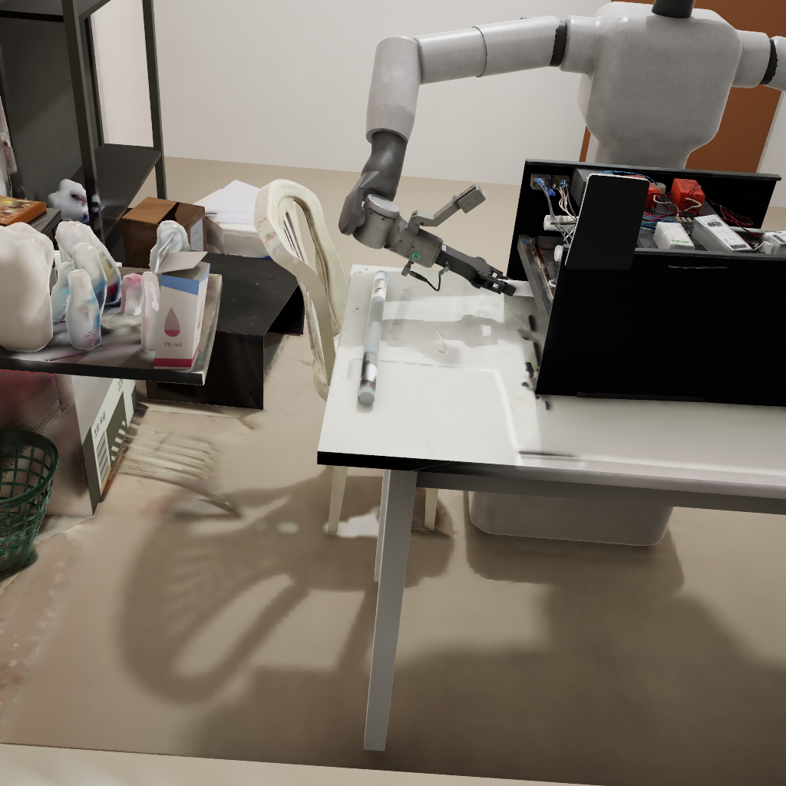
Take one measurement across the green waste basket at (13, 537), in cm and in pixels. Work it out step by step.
True span ≈ 28.4 cm
Edge pixels: (29, 431), (29, 555)
Apparent span = 555 - 431 = 124 px
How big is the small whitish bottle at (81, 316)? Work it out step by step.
True span ≈ 11.0 cm
Edge pixels: (79, 269), (84, 349)
Apparent span = √((84 - 79)² + (349 - 269)²) = 80 px
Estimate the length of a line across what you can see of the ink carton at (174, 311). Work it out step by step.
True span ≈ 15.8 cm
Edge pixels: (167, 369), (183, 251)
Apparent span = √((183 - 167)² + (369 - 251)²) = 119 px
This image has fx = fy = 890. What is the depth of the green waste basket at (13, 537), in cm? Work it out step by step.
Depth = focal length · true span / apparent span = 890 · 28.4 / 124 = 203.8 cm
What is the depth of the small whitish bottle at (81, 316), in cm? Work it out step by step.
Depth = focal length · true span / apparent span = 890 · 11.0 / 80 = 122.4 cm
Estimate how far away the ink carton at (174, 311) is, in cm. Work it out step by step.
Depth = focal length · true span / apparent span = 890 · 15.8 / 119 = 118.2 cm
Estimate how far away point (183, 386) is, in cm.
252.3
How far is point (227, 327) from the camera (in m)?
2.433
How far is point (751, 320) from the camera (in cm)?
133.2
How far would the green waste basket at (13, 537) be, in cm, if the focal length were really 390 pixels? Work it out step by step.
Depth = focal length · true span / apparent span = 390 · 28.4 / 124 = 89.3 cm
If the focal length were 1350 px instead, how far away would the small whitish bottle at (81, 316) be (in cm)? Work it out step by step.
Depth = focal length · true span / apparent span = 1350 · 11.0 / 80 = 185.6 cm
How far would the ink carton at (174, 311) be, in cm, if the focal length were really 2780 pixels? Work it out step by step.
Depth = focal length · true span / apparent span = 2780 · 15.8 / 119 = 369.1 cm
